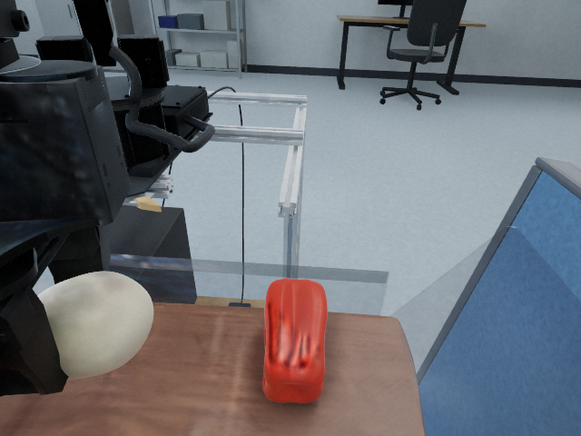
[INFO] the red ridged toy seen at <299, 377> camera depth: 18 cm
[INFO] the spot at <68, 206> distance from viewpoint: 11 cm
[INFO] distance from camera to the spot at <179, 381>: 21 cm
[INFO] distance camera to the spot at <123, 308>: 14 cm
[INFO] the spot at <47, 80> camera range: 9 cm
[INFO] nearest pick (the spot at <268, 95>, the spot at <289, 361>): the spot at <289, 361>
[INFO] measured depth of the spot at <108, 202>: 11 cm
